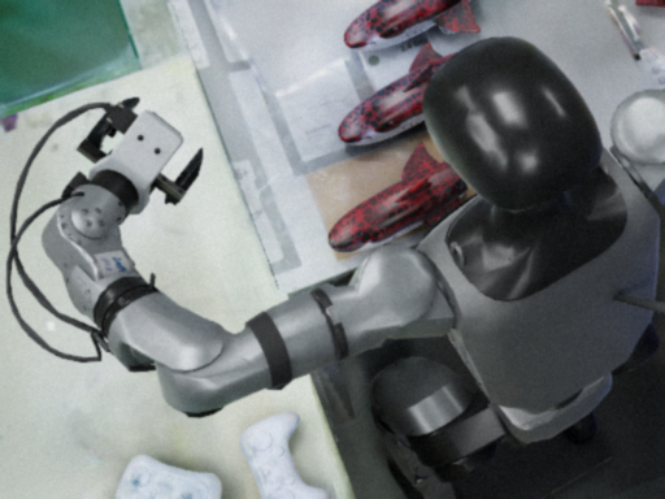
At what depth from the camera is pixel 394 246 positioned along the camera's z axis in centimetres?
112.3

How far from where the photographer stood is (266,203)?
1.480 meters

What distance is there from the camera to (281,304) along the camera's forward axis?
1107 mm

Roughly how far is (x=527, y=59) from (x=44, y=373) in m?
0.714

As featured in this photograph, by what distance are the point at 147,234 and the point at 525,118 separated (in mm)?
643

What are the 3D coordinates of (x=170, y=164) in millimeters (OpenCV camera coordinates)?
(-188, -99, 1498)

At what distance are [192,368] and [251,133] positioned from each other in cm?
50.8

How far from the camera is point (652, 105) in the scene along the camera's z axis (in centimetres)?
112.7

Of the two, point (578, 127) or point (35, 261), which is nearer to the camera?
point (578, 127)

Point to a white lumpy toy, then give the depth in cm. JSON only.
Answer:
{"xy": [265, 437], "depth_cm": 134.6}

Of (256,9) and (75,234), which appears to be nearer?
(75,234)

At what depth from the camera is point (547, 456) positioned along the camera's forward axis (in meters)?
2.116

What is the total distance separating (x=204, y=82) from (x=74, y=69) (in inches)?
6.91

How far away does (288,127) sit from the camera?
4.956ft

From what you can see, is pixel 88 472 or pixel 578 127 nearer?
pixel 578 127

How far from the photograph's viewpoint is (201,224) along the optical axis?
146.9 cm

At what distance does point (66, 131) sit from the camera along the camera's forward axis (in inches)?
60.08

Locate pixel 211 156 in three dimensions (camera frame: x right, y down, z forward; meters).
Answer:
(-0.141, -0.108, 1.497)
